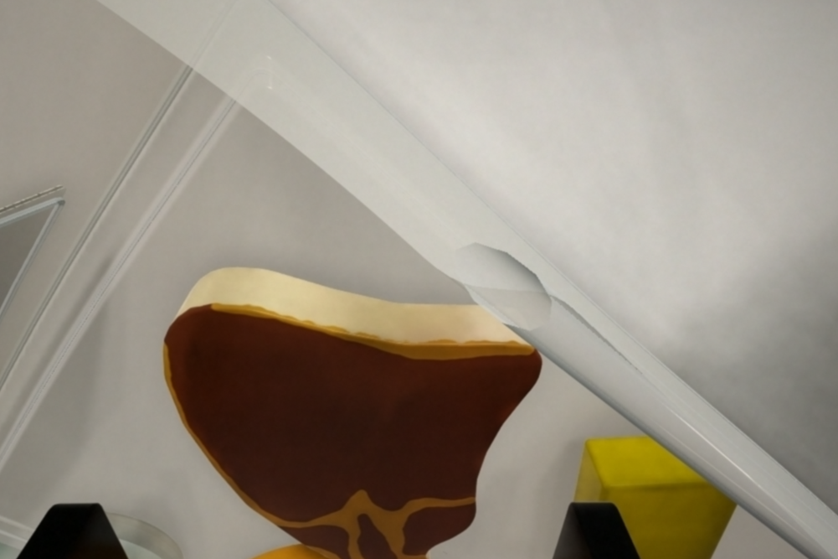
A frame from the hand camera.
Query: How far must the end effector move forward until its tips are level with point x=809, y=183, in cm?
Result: 2.0 cm
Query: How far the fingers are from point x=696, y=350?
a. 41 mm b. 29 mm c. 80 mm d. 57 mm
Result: c.
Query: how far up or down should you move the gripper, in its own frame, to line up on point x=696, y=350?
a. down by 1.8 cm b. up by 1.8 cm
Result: b.
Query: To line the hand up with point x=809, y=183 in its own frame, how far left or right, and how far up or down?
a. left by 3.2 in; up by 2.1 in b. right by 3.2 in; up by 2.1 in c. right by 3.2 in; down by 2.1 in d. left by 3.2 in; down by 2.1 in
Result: b.
